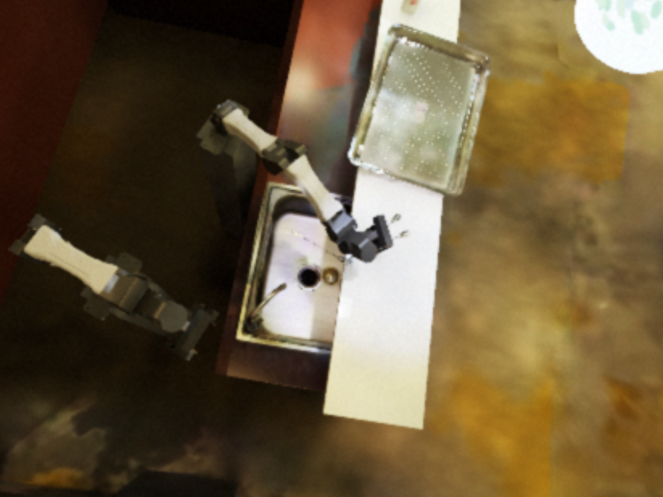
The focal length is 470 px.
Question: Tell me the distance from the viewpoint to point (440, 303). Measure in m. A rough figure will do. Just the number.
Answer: 2.5

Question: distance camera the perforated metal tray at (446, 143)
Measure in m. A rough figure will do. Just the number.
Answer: 1.6

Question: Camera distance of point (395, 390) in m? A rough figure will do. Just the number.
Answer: 1.4

